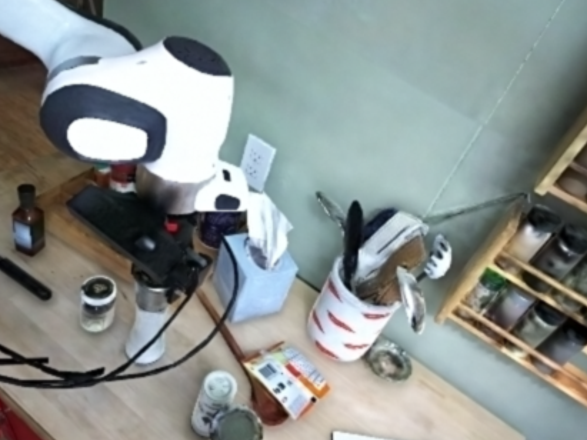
the depth at the utensil crock seen at (334, 313)? Round it.
=> 84 cm
Which object has the greater depth, the surface at (467, 389) or the surface at (406, 167)?
=> The surface at (467, 389)
The silver ladle seen at (413, 293) or the surface at (77, 140): which one is nearer the camera?
=> The surface at (77, 140)
Of the two, the surface at (133, 73) and the spice rack jar seen at (570, 239), which is closest to the camera?
=> The surface at (133, 73)
Depth reading at the surface at (72, 209)? Round it.
=> 49 cm
Depth of the surface at (313, 369) from the viewer? Round it.
=> 84 cm
Measure the surface at (77, 140) to the utensil crock seen at (334, 313), straight line. Round it.
=> 55 cm
How far off is the surface at (6, 35) from whoever took this picture? Round it.
=> 46 cm
